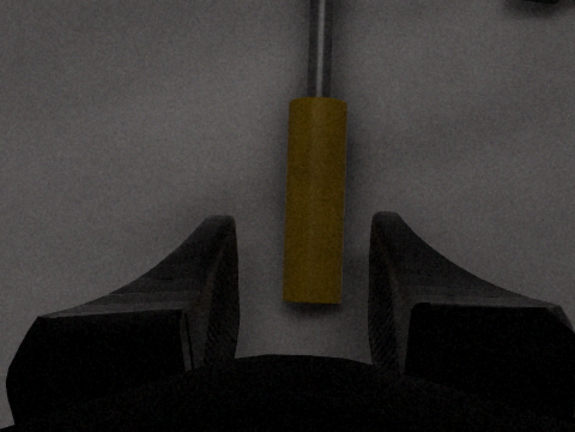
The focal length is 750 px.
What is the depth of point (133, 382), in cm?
10.2
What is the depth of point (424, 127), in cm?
19.9
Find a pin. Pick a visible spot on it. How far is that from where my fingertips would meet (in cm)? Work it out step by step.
Where the fingertips would meet: pixel (303, 257), depth ≈ 17.5 cm
Pin: pixel (325, 139), depth ≈ 18.3 cm
Forward = object depth - fingertip depth = 18.3 - 17.5 = 0.8 cm
Right of the fingertips ≈ 0.5 cm
Down from the fingertips ≈ -2.8 cm
Distance = √(forward² + right² + down²) = √(0.8² + 0.5² + (-2.8)²) = 3.0 cm
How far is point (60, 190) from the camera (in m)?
0.197
